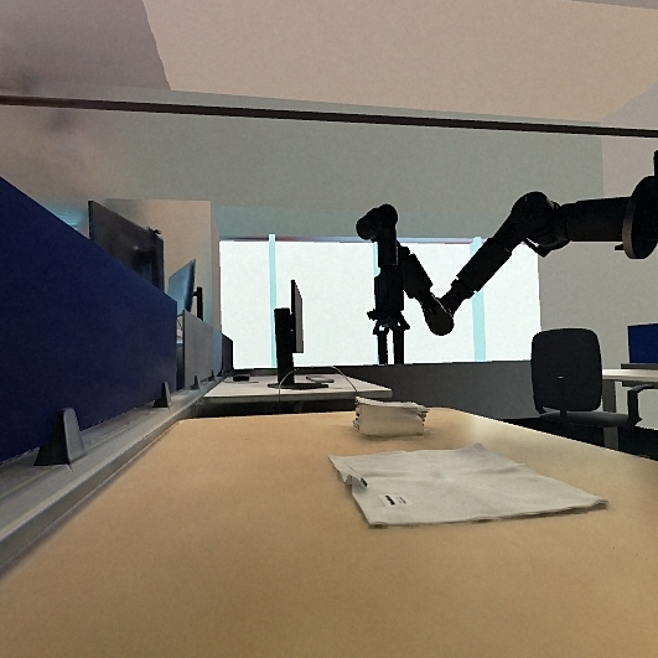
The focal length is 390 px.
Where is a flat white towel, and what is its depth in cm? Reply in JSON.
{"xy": [376, 477], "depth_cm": 58.6}
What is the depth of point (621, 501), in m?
0.487
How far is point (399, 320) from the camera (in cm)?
88.9
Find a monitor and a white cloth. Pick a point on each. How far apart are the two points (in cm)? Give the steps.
Monitor: pixel (288, 336), depth ≈ 181.7 cm
White cloth: pixel (372, 416), depth ≈ 89.0 cm
Difference in the image plane ≈ 31.5 cm
Depth difference = 181.7 − 89.0 = 92.7 cm
Total distance = √(difference in the image plane² + depth difference²) = √(31.5² + 92.7²) = 97.9 cm
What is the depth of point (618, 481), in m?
0.559
